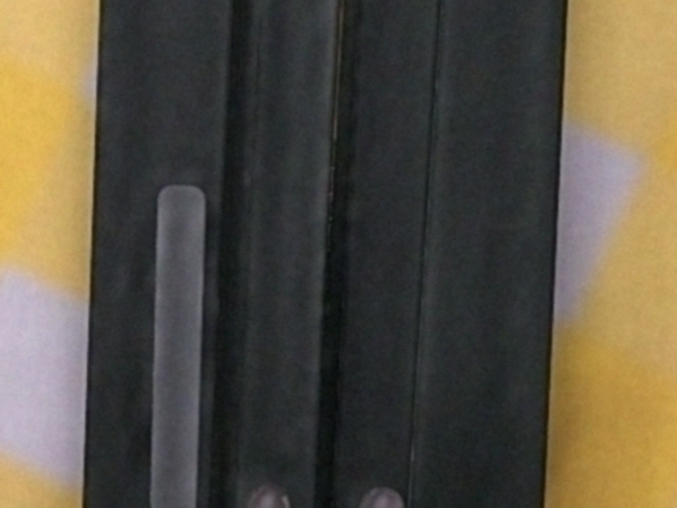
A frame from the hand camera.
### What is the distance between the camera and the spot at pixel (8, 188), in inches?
6.3in

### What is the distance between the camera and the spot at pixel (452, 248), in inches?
5.6in

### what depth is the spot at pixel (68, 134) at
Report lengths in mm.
160mm

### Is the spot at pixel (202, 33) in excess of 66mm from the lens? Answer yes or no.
yes

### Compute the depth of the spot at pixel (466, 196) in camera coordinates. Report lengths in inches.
5.6in

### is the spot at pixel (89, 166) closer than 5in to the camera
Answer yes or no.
no

